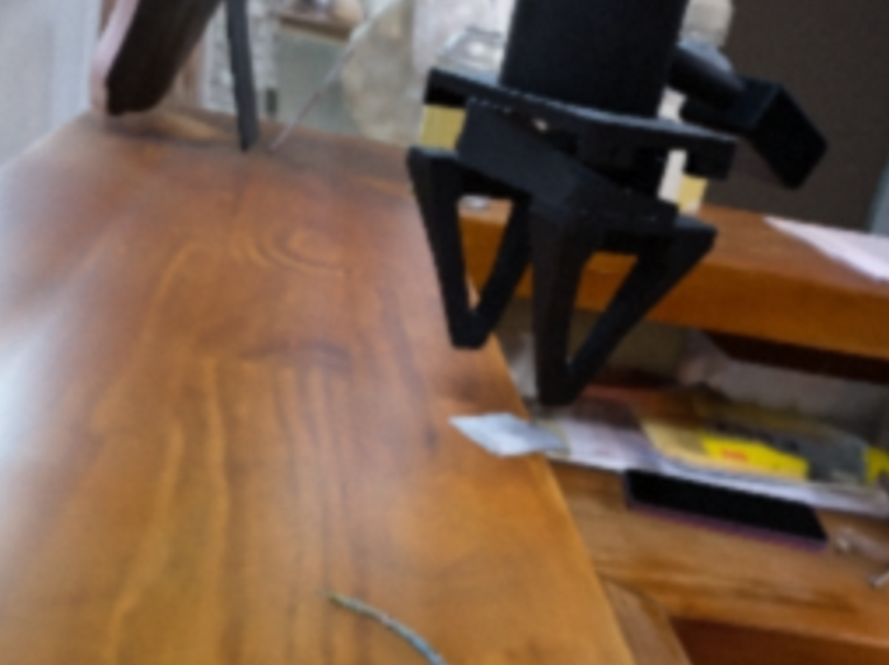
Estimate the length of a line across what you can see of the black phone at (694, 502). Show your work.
True size ~ 16.4 cm
Edge pixels: (623, 487), (825, 531)
Apparent size = sqrt((825 - 623)**2 + (531 - 487)**2) = 207 px
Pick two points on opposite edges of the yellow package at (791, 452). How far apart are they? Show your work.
True size ~ 21.5 cm
Edge pixels: (640, 403), (874, 480)
Apparent size = sqrt((874 - 640)**2 + (480 - 403)**2) = 246 px
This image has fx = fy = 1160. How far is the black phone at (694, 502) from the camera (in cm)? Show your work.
Depth = focal length * true size / apparent size = 1160 * 16.4 / 207 = 91.9 cm
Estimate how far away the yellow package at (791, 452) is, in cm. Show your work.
Depth = focal length * true size / apparent size = 1160 * 21.5 / 246 = 101.4 cm
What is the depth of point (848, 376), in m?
1.08
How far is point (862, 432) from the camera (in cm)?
109.5
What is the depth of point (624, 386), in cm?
111.8
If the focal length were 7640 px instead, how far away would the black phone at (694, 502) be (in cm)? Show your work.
Depth = focal length * true size / apparent size = 7640 * 16.4 / 207 = 605.3 cm
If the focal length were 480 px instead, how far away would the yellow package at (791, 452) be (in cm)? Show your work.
Depth = focal length * true size / apparent size = 480 * 21.5 / 246 = 42.0 cm
